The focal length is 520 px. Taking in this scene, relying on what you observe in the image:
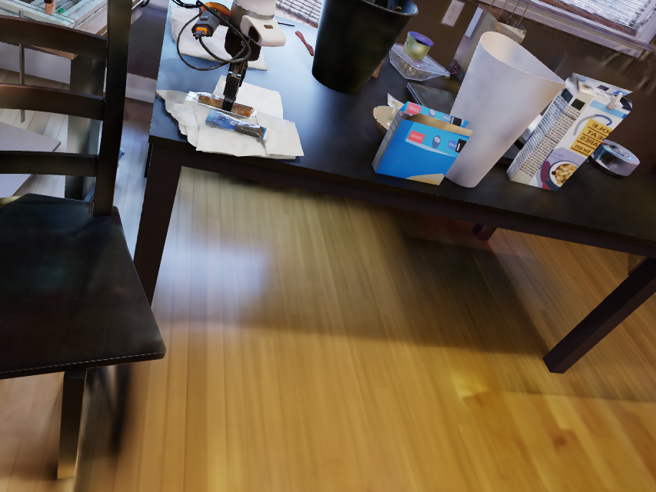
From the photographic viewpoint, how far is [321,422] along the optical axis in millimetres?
1585

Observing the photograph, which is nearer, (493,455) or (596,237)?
(596,237)

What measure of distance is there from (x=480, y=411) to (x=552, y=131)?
100.0 cm

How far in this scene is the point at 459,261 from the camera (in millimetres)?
2509

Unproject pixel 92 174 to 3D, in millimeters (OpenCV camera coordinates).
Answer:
(-561, -170, 1211)

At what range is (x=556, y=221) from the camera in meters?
1.433

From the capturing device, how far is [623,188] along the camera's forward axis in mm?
1792

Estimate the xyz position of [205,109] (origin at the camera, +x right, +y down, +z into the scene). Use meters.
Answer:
(-0.277, -0.309, 1.162)

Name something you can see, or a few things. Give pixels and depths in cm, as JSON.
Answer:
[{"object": "tall white container", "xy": [514, 97], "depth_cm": 118.4}, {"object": "black chair", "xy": [27, 259], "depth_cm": 108.0}, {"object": "blue snack box", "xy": [424, 157], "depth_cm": 125.6}]

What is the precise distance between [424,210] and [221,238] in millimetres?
914

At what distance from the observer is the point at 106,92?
3.639 feet

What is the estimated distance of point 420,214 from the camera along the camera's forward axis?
8.872 feet

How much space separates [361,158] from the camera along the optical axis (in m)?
1.288

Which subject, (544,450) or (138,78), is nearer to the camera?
(544,450)

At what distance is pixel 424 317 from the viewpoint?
211.7 cm

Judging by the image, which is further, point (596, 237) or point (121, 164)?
point (121, 164)

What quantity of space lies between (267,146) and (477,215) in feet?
2.166

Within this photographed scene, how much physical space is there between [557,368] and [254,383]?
1274 mm
